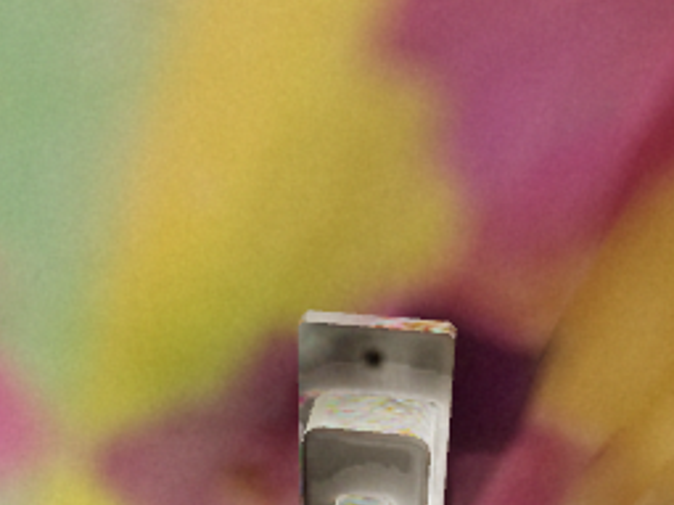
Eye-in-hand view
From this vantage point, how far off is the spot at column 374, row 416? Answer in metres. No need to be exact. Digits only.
0.14

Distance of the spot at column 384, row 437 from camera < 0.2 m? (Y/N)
Y.

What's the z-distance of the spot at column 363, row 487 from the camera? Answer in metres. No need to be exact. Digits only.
0.14

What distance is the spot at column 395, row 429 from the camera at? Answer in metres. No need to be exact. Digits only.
0.13

